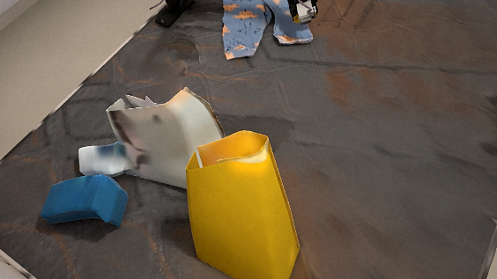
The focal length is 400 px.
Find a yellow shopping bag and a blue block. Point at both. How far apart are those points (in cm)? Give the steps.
Yellow shopping bag: at (240, 201), depth ≈ 103.8 cm
Blue block: at (99, 190), depth ≈ 111.2 cm
Difference across the image ≈ 39.1 cm
Depth difference = 111.2 - 103.8 = 7.4 cm
Distance = √(difference across the image² + depth difference²) = √(39.1² + 7.4²) = 39.8 cm
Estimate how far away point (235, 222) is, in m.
1.05
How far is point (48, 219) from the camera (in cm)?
118.5
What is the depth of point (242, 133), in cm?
109.5
